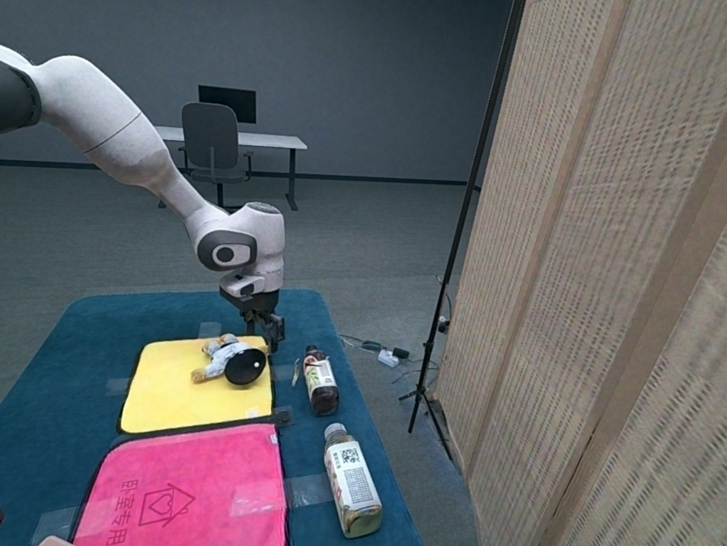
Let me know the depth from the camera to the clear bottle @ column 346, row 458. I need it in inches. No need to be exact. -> 26
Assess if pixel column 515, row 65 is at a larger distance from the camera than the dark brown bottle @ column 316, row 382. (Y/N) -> Y.
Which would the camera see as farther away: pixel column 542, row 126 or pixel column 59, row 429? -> pixel column 542, row 126
